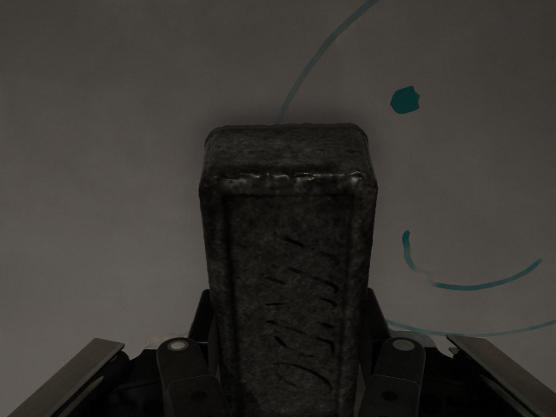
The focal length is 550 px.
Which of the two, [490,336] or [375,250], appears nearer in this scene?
[375,250]

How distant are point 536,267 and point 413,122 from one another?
8.7 centimetres

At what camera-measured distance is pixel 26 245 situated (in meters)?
0.213

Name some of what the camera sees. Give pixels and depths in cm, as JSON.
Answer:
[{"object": "grey rectangular block", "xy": [274, 285], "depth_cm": 17.3}]

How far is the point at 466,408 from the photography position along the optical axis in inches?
5.63

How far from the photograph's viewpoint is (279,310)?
17.9 cm

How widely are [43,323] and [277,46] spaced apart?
6.21 inches

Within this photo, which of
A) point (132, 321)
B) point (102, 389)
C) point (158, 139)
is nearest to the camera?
point (102, 389)

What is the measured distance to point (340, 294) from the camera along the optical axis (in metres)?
0.175

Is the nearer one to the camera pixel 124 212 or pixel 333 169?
pixel 333 169

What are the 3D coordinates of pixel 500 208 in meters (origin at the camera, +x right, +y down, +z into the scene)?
(0.083, 0.000, 0.205)

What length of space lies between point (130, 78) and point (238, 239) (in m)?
0.063

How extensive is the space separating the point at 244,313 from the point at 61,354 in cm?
11.6

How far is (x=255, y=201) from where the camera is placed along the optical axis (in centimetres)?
15.5

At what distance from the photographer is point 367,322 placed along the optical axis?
0.167 metres

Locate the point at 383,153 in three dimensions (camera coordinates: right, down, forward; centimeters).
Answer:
(3.7, -1.9, 19.1)

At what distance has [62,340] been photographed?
0.243 metres

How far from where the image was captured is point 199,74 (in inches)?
6.88
